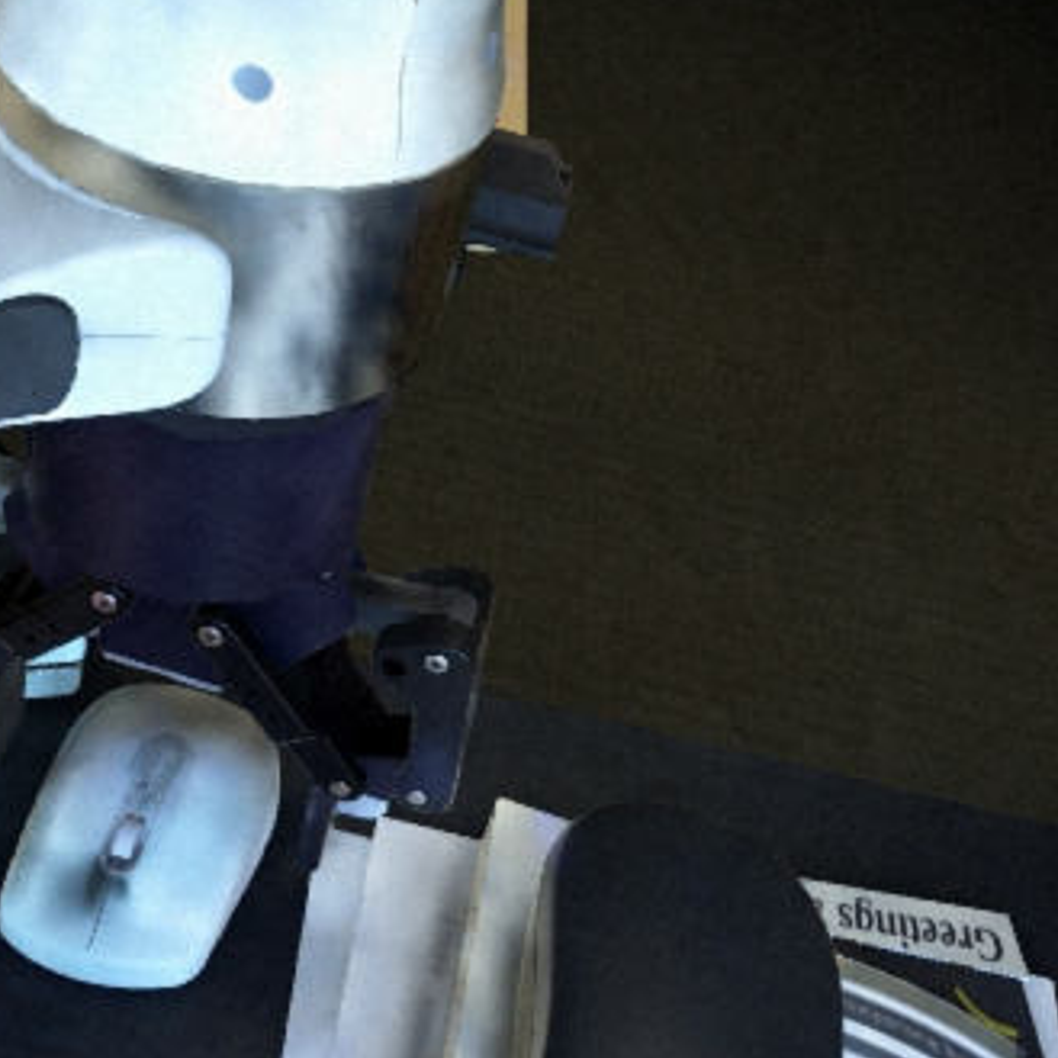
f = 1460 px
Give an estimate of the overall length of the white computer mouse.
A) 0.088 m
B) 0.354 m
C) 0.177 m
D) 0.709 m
A) 0.088 m

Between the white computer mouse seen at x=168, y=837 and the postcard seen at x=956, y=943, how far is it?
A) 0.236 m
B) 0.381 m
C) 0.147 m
A) 0.236 m

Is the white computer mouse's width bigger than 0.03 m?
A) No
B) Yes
B) Yes

